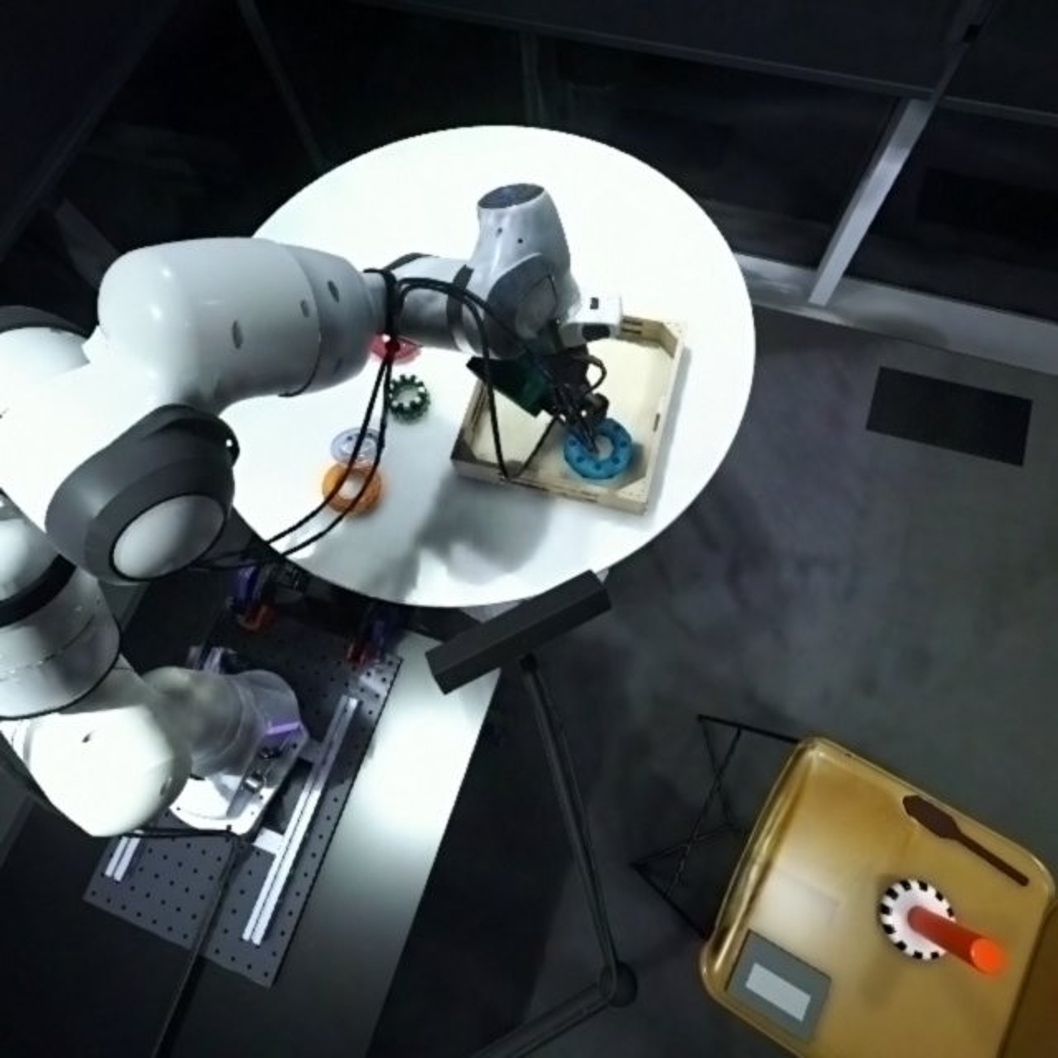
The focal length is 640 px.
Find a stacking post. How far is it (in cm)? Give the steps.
Pixel: (915, 926)
Endpoints: (917, 958), (954, 917)
Apparent span = √((954 − 917)² + (958 − 917)²) = 55 px
Physical span ≈ 8.4 cm
Depth = focal length × physical span ÷ apparent span = 640 × 8.4 ÷ 55 = 97.7 cm
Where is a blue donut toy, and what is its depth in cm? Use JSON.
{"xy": [587, 470], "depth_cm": 88.8}
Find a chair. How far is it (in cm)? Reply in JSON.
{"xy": [791, 872], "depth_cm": 102.1}
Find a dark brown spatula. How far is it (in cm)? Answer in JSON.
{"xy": [944, 827], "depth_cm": 101.5}
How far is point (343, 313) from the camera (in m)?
0.460
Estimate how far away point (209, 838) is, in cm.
91.0
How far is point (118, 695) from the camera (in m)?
0.584
